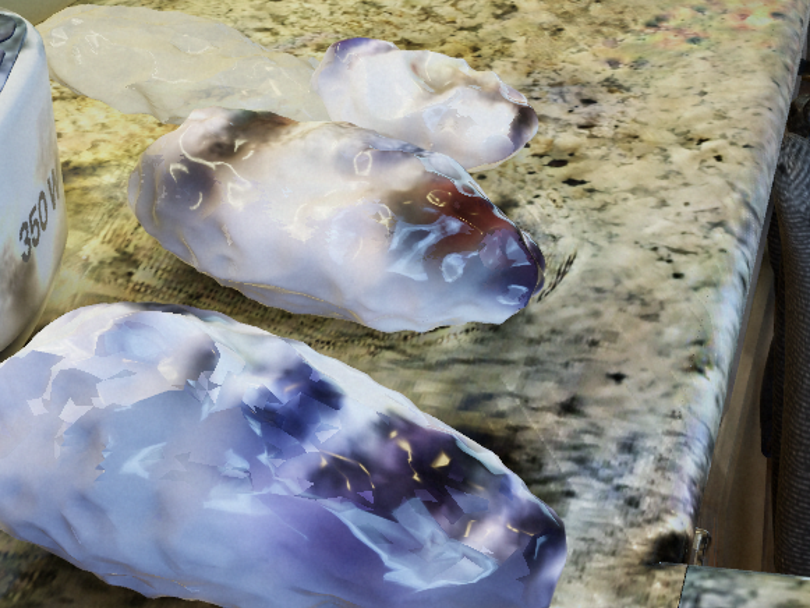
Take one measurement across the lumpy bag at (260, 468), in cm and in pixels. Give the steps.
Physical span ≈ 10.8 cm
Edges: (212, 603), (305, 343)
Span in the image = sqrt((305 - 212)^2 + (603 - 343)^2) = 276 px
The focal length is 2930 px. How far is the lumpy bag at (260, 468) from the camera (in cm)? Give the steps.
Depth = focal length * physical span / span in the image = 2930 * 10.8 / 276 = 114.7 cm
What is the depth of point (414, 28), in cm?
161.3
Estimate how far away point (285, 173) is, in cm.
131.8
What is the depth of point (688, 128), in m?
1.50
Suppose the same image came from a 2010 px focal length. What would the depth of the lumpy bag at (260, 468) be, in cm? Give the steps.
Depth = focal length * physical span / span in the image = 2010 * 10.8 / 276 = 78.7 cm
